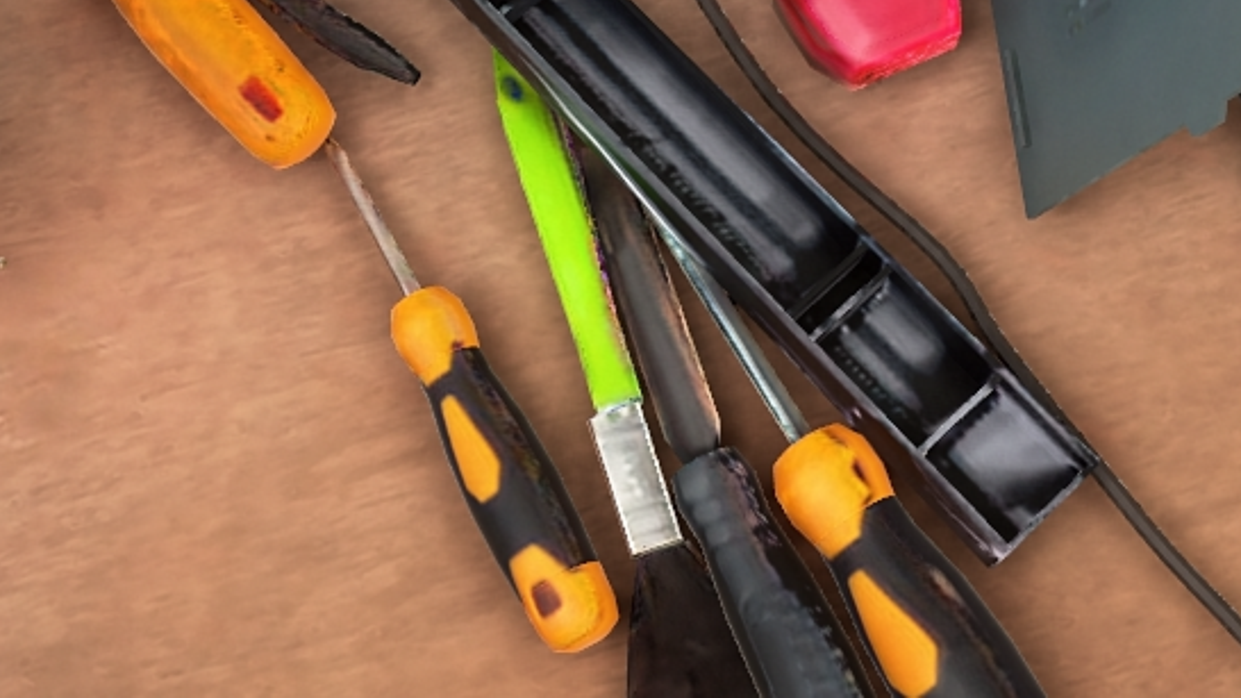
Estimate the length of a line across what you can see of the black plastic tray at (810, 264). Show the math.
Actual size ~ 3.2 cm
Edge pixels: (620, 181), (717, 84)
Size in pixels = sqrt((717 - 620)**2 + (181 - 84)**2) = 137 px
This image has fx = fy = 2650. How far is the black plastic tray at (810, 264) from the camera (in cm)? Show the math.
Depth = focal length * actual size / size in pixels = 2650 * 3.2 / 137 = 61.9 cm
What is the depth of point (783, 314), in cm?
59.9
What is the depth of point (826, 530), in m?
0.582
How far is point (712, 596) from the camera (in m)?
0.590
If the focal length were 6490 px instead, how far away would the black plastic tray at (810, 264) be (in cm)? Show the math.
Depth = focal length * actual size / size in pixels = 6490 * 3.2 / 137 = 151.6 cm
